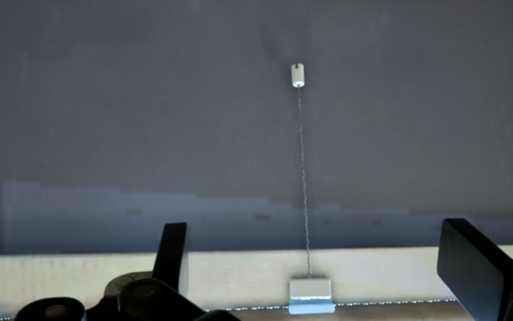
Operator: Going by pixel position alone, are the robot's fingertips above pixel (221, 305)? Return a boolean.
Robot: True.
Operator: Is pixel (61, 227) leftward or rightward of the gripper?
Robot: Left, that's it.
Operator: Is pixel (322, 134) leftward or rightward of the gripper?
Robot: Right, that's it.
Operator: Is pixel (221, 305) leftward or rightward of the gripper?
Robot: Left, that's it.
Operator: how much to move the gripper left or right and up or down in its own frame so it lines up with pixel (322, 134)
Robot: The sideways and vertical offset from the gripper's axis to pixel (322, 134) is 8.0 centimeters to the right and 5.7 centimeters down.
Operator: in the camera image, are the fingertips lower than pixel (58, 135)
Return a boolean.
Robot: True.
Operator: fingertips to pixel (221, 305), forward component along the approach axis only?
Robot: About 23.4 centimeters along the axis.
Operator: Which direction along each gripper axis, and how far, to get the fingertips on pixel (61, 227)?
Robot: Shift 18.9 centimeters to the left, 13.1 centimeters down and 29.3 centimeters forward.
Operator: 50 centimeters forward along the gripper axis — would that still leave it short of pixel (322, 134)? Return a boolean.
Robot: false
